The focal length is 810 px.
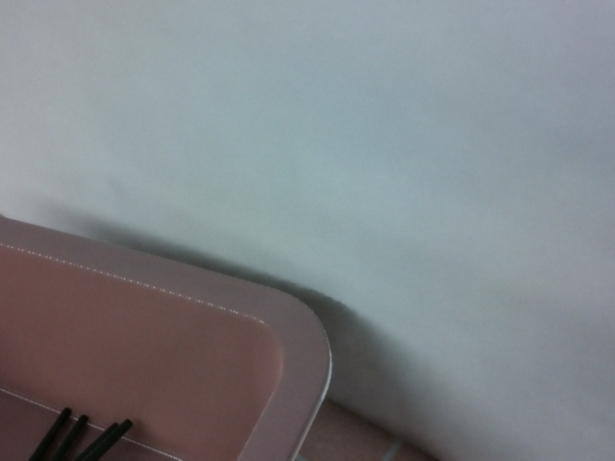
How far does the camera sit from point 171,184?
0.304 metres

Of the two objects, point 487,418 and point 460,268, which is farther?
point 487,418

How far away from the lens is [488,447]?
28.4cm

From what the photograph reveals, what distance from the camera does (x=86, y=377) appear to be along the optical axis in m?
0.335

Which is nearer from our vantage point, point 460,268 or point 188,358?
point 460,268

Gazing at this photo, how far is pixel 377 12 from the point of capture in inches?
7.14

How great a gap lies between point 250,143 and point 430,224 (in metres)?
0.064

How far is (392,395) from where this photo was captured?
305mm

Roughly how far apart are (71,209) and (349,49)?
0.234m

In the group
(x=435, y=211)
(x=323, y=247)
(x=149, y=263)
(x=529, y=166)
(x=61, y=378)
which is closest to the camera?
(x=529, y=166)

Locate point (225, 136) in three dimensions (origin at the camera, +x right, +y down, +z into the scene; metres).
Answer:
(-0.026, -0.030, 0.257)

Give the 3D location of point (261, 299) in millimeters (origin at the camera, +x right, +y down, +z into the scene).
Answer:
(-15, 23, 270)

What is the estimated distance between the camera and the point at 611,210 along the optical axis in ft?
0.582

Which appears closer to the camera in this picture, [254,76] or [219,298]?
[254,76]

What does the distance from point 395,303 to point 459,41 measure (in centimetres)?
10.8

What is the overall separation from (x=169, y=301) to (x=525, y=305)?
124mm

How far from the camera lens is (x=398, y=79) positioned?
0.627ft

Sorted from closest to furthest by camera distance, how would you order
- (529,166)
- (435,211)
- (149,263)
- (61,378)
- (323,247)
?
(529,166)
(435,211)
(323,247)
(149,263)
(61,378)

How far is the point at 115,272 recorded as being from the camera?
29.2cm

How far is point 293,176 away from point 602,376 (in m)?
0.104

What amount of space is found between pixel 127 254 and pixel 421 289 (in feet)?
0.375

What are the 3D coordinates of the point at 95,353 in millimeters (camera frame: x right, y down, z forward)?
(-85, 49, 323)

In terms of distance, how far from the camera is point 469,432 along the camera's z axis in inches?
11.26
